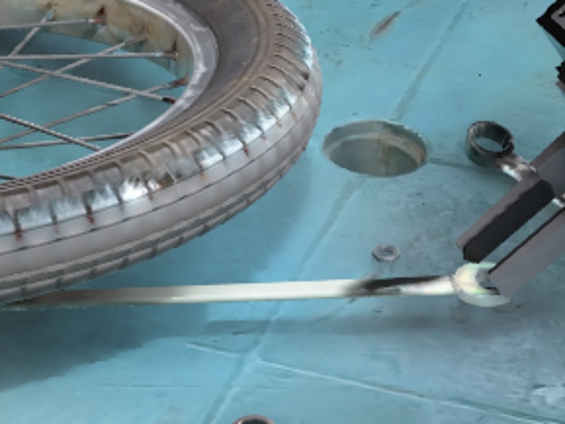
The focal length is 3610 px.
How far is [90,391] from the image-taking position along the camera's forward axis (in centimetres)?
152.2

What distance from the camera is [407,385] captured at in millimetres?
1536

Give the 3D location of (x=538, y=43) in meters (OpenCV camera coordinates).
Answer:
(0.127, -0.084, 1.795)

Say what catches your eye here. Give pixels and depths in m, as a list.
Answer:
- silver wrench (474, 294): 1.532 m
- wheel (233, 53): 1.572 m

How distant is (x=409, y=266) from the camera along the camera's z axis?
1.616 m

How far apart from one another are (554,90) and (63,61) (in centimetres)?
23.9

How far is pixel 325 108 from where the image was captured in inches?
68.19

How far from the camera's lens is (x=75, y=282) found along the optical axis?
1.441 m

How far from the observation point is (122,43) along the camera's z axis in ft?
5.439

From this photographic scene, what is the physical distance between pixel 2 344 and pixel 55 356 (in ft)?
0.079

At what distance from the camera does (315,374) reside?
1.540m

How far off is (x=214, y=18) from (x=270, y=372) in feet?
0.584

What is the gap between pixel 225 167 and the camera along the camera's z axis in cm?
147.7

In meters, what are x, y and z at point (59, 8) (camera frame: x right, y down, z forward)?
(-0.105, -0.096, 1.703)

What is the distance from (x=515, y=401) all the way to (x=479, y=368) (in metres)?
0.028
